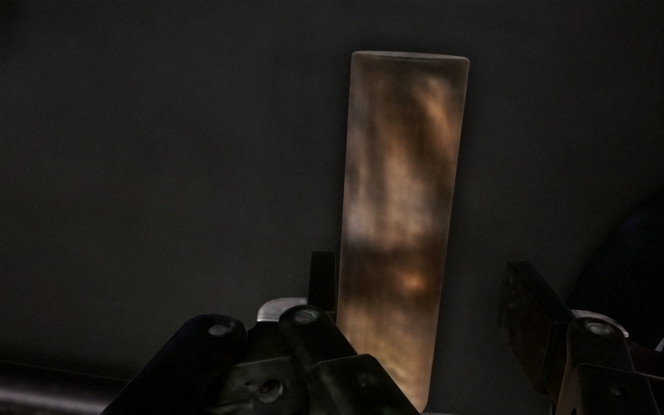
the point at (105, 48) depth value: 17.0 centimetres
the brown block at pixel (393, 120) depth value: 14.6 centimetres
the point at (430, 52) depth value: 17.2 centimetres
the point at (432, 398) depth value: 21.4 centimetres
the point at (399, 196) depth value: 15.2 centimetres
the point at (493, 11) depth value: 16.8 centimetres
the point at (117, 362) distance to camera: 20.7 centimetres
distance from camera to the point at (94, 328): 20.3 centimetres
